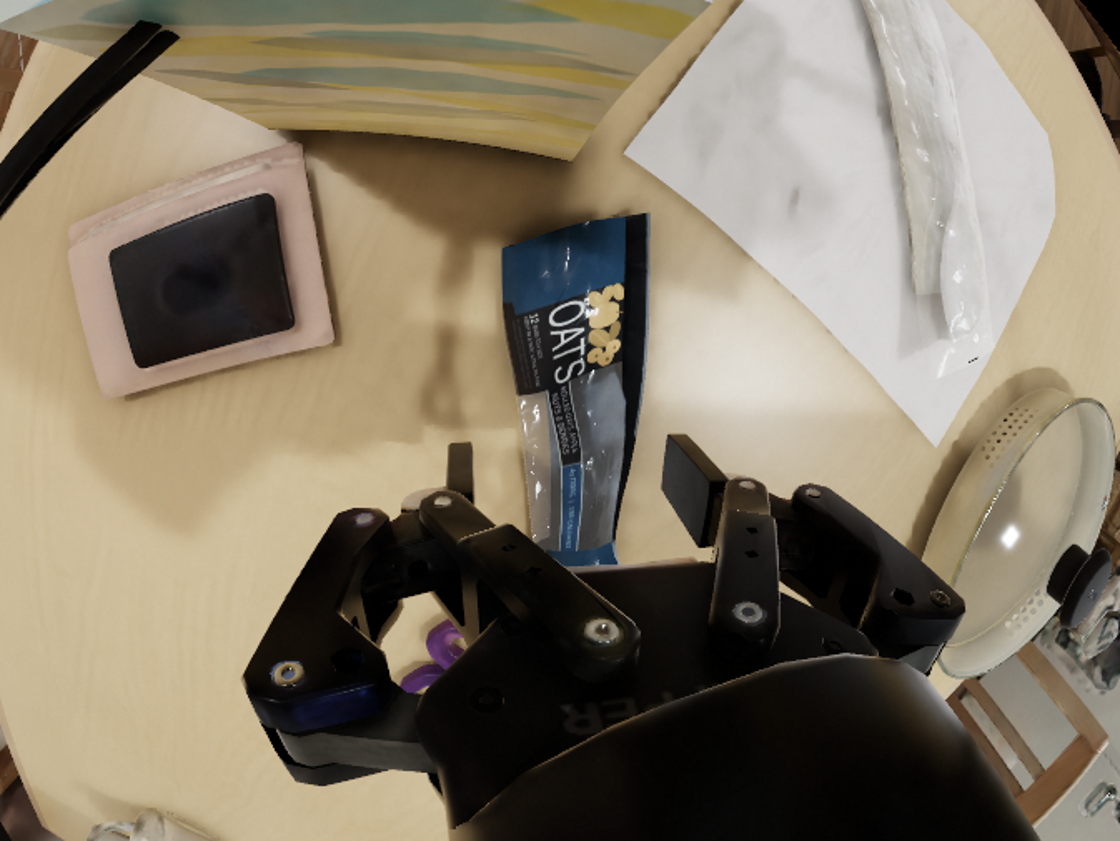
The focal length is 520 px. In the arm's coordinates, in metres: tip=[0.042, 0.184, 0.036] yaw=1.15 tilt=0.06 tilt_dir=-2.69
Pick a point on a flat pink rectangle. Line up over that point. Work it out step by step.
Flat pink rectangle: at (258, 263)
Where the gripper would land: (563, 446)
Offset right in the image ≈ -0.104 m
Offset up in the image ≈ 0.073 m
Image right, in the arm's axes = (cos(yaw), sin(yaw)) = (cos(1.15), sin(1.15)) = (0.408, 0.913)
Image up, in the arm's axes = (-sin(yaw), cos(yaw)) = (-0.913, 0.408)
Move = offset right × image right + offset up × image up = -0.104 × (0.408, 0.913) + 0.073 × (-0.913, 0.408) = (-0.109, -0.065) m
Target = tip + move = (0.042, 0.184) + (-0.109, -0.065) = (-0.067, 0.119) m
Length of the move = √((-0.109)² + (-0.065)²) = 0.127 m
Already lined up (within 0.02 m)? 0.127 ≥ 0.02, so no
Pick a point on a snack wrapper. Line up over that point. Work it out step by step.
Snack wrapper: at (561, 295)
Where the gripper would land: (563, 446)
Offset right in the image ≈ -0.001 m
Offset up in the image ≈ 0.054 m
Image right, in the arm's axes = (cos(yaw), sin(yaw)) = (cos(1.15), sin(1.15)) = (0.408, 0.913)
Image up, in the arm's axes = (-sin(yaw), cos(yaw)) = (-0.913, 0.408)
Move = offset right × image right + offset up × image up = -0.001 × (0.408, 0.913) + 0.054 × (-0.913, 0.408) = (-0.050, 0.021) m
Target = tip + move = (0.042, 0.184) + (-0.050, 0.021) = (-0.008, 0.205) m
Length of the move = √((-0.050)² + 0.021²) = 0.054 m
Already lined up (within 0.02 m)? 0.054 ≥ 0.02, so no
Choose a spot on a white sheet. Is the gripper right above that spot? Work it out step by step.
White sheet: at (796, 119)
Where the gripper would land: (563, 446)
Offset right in the image ≈ 0.095 m
Offset up in the image ≈ 0.130 m
Image right, in the arm's axes = (cos(yaw), sin(yaw)) = (cos(1.15), sin(1.15)) = (0.408, 0.913)
Image up, in the arm's axes = (-sin(yaw), cos(yaw)) = (-0.913, 0.408)
Move = offset right × image right + offset up × image up = 0.095 × (0.408, 0.913) + 0.130 × (-0.913, 0.408) = (-0.080, 0.140) m
Target = tip + move = (0.042, 0.184) + (-0.080, 0.140) = (-0.038, 0.324) m
Length of the move = √((-0.080)² + 0.140²) = 0.161 m
Lined up (within 0.02 m)? 0.161 ≥ 0.02, so no
